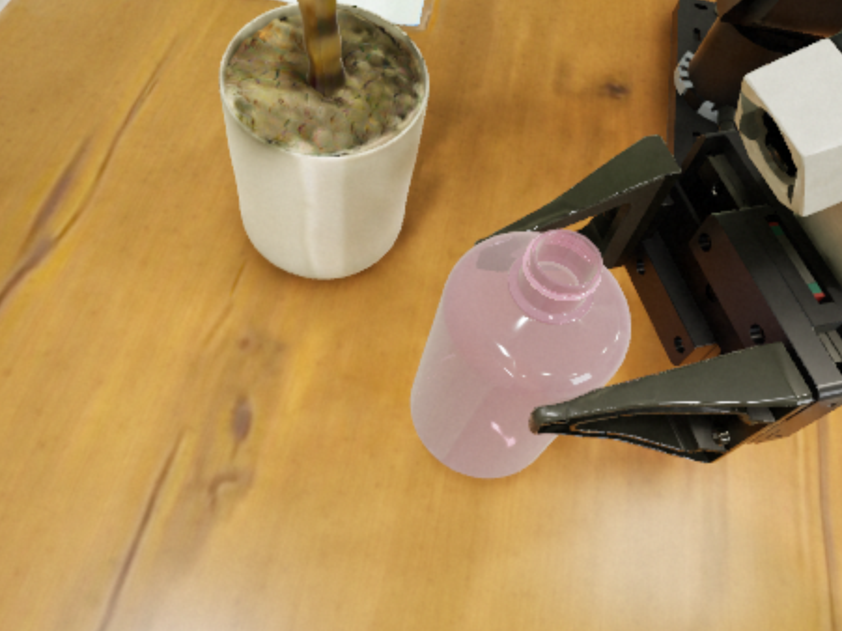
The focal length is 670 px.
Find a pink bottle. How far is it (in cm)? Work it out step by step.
Location: (473, 368)
Edge pixels: (444, 285), (569, 401)
Size in the image = √((569 - 444)² + (401 - 285)²) = 171 px
Actual size ≈ 5.5 cm
Distance = focal length × actual size / size in the image = 670 × 5.5 / 171 = 21.5 cm
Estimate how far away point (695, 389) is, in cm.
20.1
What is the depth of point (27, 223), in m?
0.390
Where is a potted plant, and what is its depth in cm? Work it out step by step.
Location: (307, 152)
Edge pixels: (222, 59), (427, 100)
Size in the image = √((427 - 222)² + (100 - 59)²) = 209 px
Actual size ≈ 10.2 cm
Distance = focal length × actual size / size in the image = 670 × 10.2 / 209 = 32.7 cm
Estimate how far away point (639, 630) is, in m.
0.304
